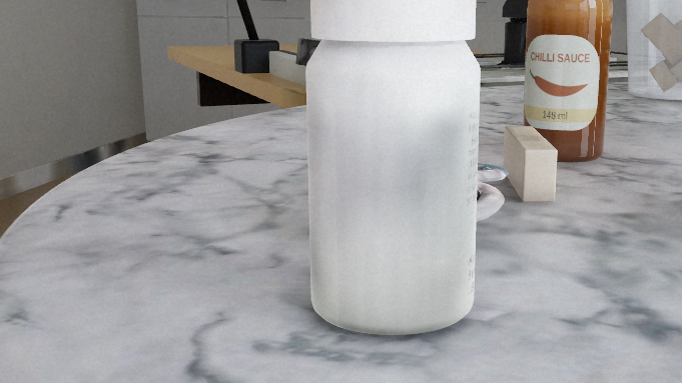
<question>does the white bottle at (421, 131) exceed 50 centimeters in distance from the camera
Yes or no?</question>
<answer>no</answer>
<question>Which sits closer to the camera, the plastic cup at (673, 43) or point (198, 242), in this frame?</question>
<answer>point (198, 242)</answer>
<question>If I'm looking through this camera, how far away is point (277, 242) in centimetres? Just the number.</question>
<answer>34.6</answer>
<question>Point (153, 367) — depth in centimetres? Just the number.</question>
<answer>23.2</answer>
